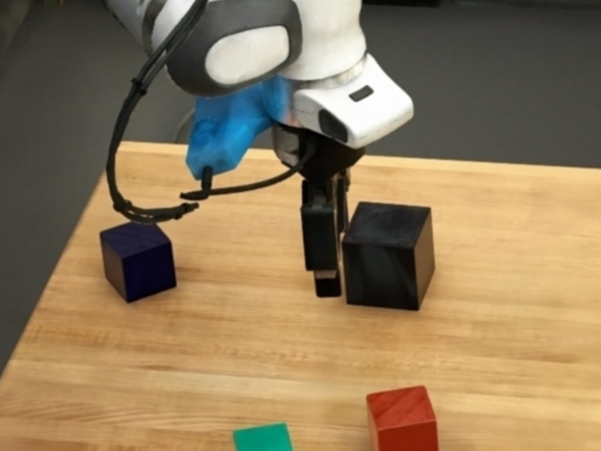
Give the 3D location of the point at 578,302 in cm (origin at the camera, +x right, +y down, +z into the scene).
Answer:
(24.4, 6.8, 268.9)

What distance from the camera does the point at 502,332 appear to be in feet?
8.73

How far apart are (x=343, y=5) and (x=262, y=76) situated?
3.41 inches

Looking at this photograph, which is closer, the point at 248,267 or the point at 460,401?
the point at 460,401

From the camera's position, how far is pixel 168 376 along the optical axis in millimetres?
2644

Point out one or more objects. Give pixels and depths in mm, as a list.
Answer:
- dark blue cube (137, 248): 2721 mm
- black cube (385, 237): 2676 mm
- red cube (402, 449): 2490 mm

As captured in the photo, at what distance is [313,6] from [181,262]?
18.29 inches

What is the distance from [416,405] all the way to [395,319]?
20.2cm

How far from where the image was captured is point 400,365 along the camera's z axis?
263.2cm

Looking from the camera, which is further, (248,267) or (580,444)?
(248,267)

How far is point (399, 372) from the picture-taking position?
8.608ft

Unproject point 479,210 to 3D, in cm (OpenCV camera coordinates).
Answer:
(16.5, -1.4, 282.2)

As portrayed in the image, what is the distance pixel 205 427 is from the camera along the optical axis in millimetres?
2580

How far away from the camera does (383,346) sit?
265.7cm

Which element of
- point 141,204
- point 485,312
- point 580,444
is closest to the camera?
point 580,444

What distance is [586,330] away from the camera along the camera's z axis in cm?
265.3

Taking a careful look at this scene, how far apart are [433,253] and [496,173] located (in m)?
0.17

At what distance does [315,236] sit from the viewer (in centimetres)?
248.1
